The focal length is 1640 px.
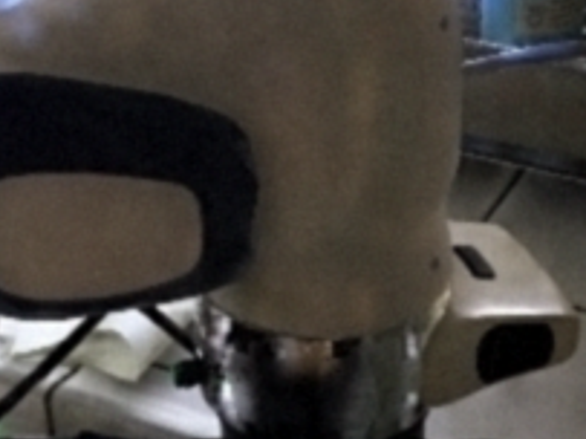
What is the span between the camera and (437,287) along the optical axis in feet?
1.728

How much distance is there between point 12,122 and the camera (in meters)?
0.457

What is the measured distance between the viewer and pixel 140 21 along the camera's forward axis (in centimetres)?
46.4

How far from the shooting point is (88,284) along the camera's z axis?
1.574 feet

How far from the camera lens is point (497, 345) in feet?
1.818

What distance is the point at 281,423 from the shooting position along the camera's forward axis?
0.535m

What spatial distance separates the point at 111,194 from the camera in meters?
0.463

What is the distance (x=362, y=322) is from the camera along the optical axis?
0.512 metres
